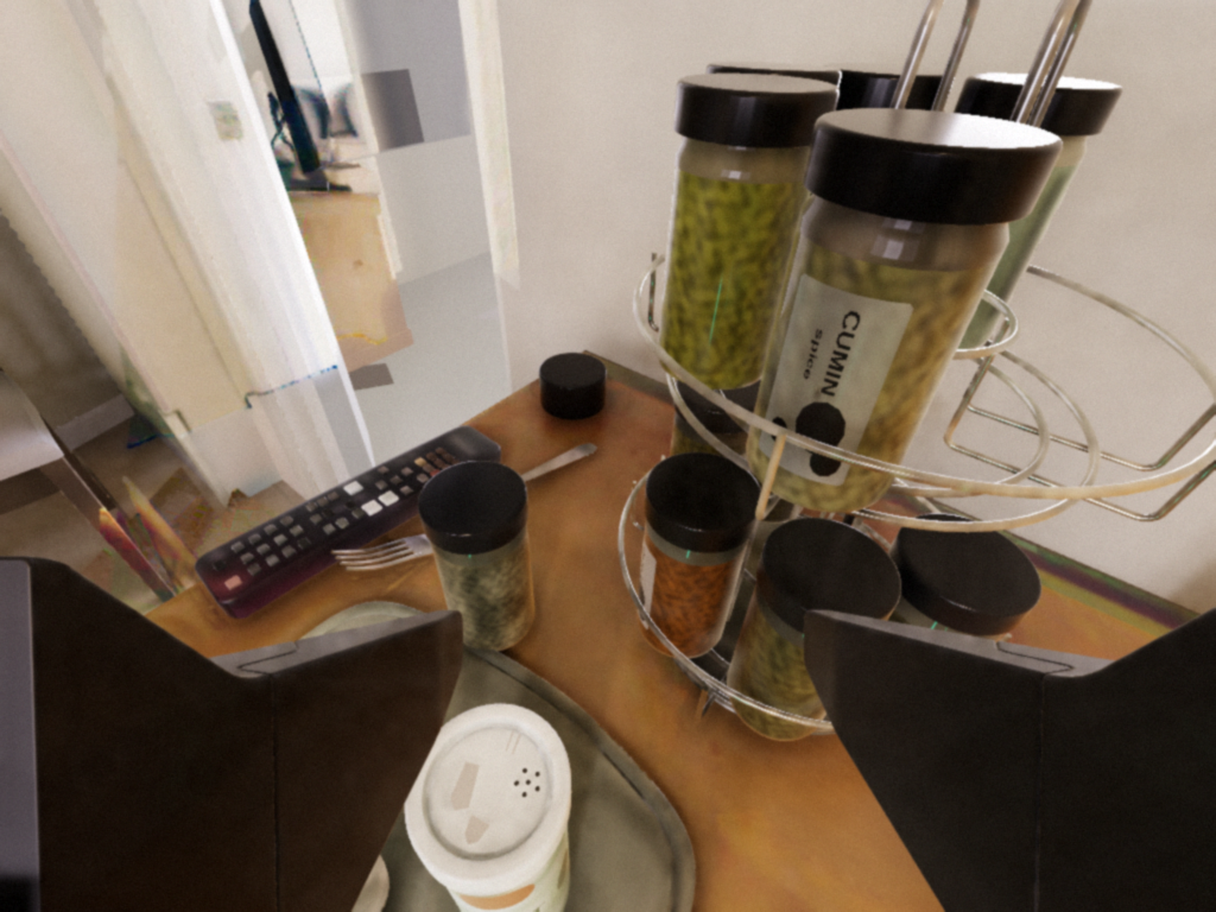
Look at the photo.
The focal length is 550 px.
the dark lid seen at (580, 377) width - 5.1 centimetres.
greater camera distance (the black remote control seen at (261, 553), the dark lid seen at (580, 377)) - The dark lid.
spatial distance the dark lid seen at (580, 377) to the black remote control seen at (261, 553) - 23.1 centimetres.
